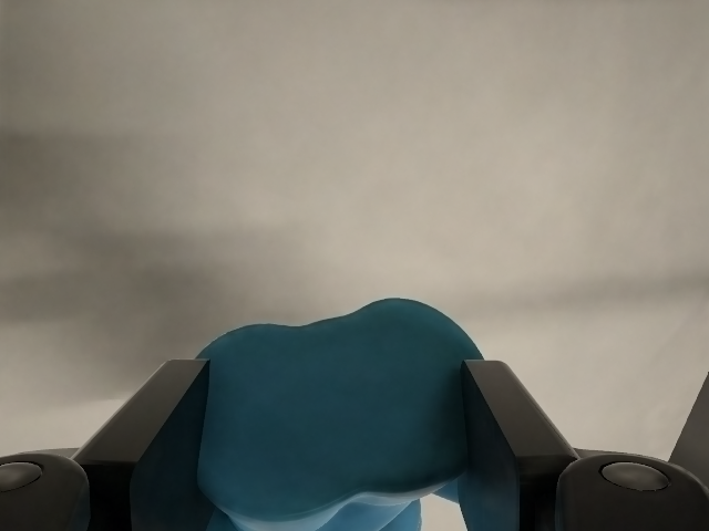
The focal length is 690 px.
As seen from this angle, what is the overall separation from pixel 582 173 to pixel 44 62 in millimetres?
180

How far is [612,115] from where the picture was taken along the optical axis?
0.797 ft

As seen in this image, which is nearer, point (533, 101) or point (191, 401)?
point (191, 401)

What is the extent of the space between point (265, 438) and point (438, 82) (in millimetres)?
147

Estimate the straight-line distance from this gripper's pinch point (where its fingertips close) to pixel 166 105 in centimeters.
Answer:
11.5

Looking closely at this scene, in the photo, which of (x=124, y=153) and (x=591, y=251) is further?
(x=591, y=251)

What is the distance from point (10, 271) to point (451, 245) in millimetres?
141

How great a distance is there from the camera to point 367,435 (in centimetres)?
9.3

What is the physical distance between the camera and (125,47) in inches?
6.78

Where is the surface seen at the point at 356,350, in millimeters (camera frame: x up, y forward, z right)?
(-12, 101, 0)

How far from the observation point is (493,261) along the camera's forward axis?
0.26 m

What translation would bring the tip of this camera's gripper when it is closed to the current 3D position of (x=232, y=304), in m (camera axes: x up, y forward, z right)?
(0.010, 0.120, -0.037)

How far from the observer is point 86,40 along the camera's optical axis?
0.17m

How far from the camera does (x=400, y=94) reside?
0.681ft

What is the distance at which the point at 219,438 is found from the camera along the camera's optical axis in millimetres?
92

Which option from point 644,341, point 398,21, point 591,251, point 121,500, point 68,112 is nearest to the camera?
point 121,500

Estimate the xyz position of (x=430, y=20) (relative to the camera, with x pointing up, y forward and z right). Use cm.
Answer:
(7.1, 19.9, 2.2)

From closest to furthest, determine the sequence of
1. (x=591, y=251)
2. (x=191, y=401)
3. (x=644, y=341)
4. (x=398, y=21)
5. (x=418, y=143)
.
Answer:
(x=191, y=401), (x=398, y=21), (x=418, y=143), (x=591, y=251), (x=644, y=341)

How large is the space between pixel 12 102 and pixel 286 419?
0.12m

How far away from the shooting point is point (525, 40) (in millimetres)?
215

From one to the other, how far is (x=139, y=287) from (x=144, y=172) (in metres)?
0.04

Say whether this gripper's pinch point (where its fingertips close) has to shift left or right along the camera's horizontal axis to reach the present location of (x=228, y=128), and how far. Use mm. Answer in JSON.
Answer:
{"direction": "left", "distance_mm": 33}

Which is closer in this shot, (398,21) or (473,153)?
(398,21)

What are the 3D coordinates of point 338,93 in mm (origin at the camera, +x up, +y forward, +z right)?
(50, 200, -5)

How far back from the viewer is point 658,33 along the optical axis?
0.23m

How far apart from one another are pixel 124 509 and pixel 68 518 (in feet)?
0.05

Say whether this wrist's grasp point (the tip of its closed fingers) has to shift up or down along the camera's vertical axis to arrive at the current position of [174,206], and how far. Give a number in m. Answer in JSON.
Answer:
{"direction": "up", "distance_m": 0.040}
